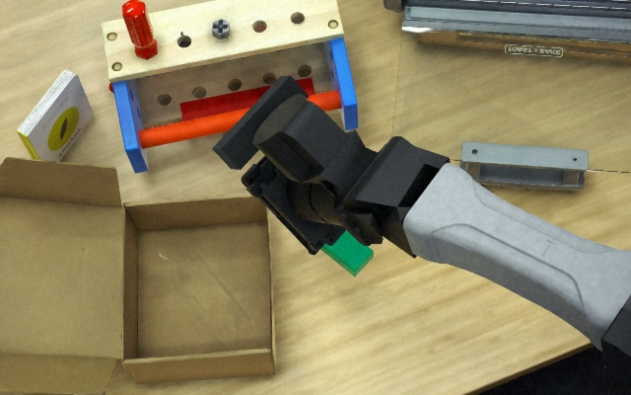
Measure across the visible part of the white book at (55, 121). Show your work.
Physical size ~ 9.1 cm
Edges: (30, 155), (82, 88)
Apparent size = sqrt((82 - 30)**2 + (155 - 88)**2) = 85 px
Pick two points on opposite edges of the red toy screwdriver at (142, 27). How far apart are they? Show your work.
Physical size ~ 2.5 cm
Edges: (128, 33), (151, 25)
Apparent size = sqrt((151 - 128)**2 + (33 - 25)**2) = 24 px
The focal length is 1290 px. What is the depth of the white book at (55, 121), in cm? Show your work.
Depth = focal length * physical size / apparent size = 1290 * 9.1 / 85 = 138.1 cm
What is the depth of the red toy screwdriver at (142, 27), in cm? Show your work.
Depth = focal length * physical size / apparent size = 1290 * 2.5 / 24 = 134.4 cm
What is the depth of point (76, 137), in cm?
143.2
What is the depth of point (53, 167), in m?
1.252
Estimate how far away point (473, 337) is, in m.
1.315
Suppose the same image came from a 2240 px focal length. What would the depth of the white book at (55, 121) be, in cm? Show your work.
Depth = focal length * physical size / apparent size = 2240 * 9.1 / 85 = 239.8 cm
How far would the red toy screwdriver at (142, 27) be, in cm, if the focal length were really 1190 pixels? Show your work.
Depth = focal length * physical size / apparent size = 1190 * 2.5 / 24 = 124.0 cm
